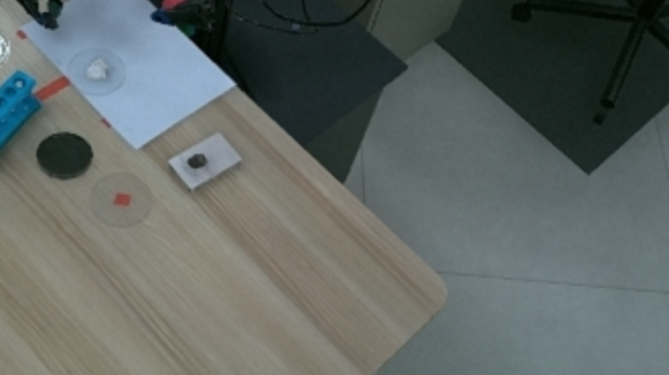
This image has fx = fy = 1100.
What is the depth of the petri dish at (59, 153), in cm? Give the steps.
Actual size ≈ 9.0 cm
Edge pixels: (34, 154), (94, 154)
Apparent size = 94 − 34 = 60 px
Depth = focal length × actual size / apparent size = 1100 × 9.0 / 60 = 165.0 cm
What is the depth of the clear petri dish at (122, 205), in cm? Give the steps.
Actual size ≈ 9.5 cm
Edge pixels: (89, 200), (154, 200)
Apparent size = 154 − 89 = 65 px
Depth = focal length × actual size / apparent size = 1100 × 9.5 / 65 = 160.8 cm
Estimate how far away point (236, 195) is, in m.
1.684
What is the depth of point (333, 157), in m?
2.289
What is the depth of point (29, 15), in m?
1.823
